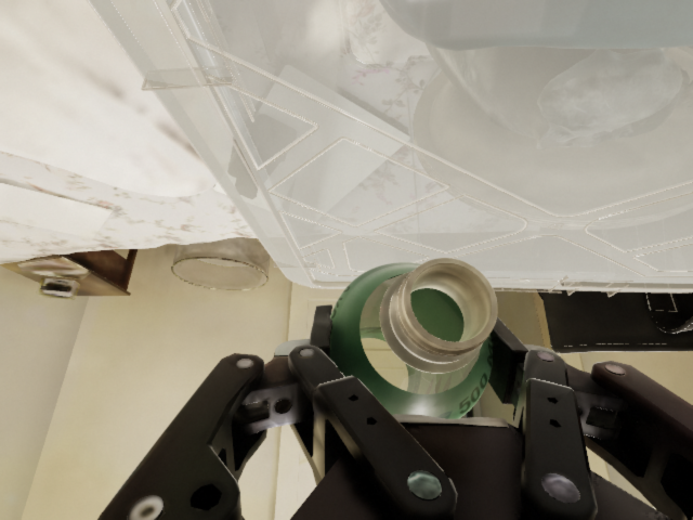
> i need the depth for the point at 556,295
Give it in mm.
449 mm
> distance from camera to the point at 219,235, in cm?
81.6 cm
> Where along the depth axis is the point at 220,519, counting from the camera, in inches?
2.6 in
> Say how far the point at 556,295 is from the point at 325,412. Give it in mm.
441 mm
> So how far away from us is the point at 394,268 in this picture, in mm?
146 mm
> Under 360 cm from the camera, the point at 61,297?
yes
